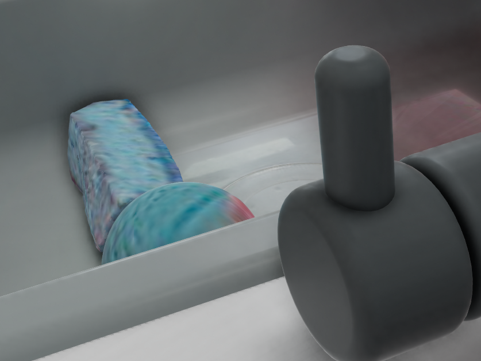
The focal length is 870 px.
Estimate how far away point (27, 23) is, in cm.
28.7
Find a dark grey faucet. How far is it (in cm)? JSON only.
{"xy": [385, 269], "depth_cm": 10.6}
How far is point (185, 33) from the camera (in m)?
0.309
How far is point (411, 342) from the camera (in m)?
0.112
